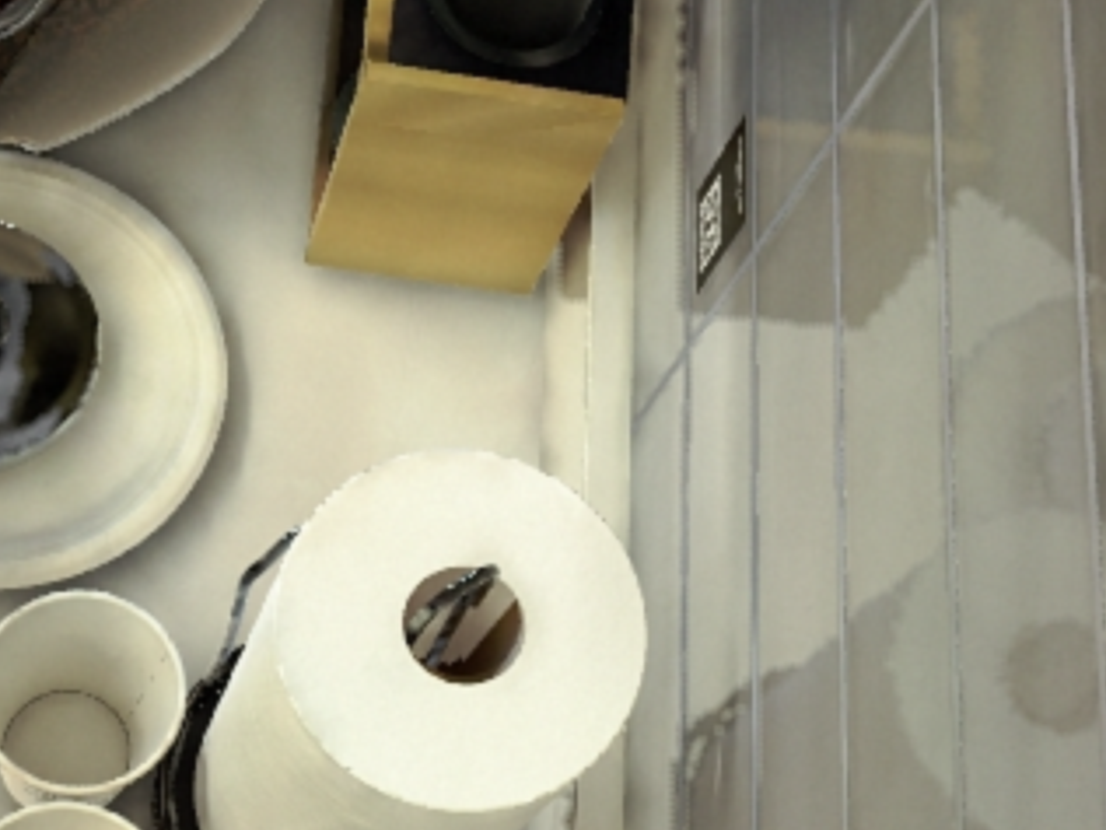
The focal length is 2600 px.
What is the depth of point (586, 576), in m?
0.943
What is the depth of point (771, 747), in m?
0.935
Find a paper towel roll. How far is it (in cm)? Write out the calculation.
Location: (323, 730)
Edges: (280, 564), (531, 815)
Apparent span = sqrt((531 - 280)^2 + (815 - 564)^2) = 355 px
Real span: about 12.5 cm
Distance = focal length * real span / apparent span = 2600 * 12.5 / 355 = 91.5 cm
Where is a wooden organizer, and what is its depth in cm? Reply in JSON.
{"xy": [404, 194], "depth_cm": 124.0}
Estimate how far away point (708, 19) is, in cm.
115.3
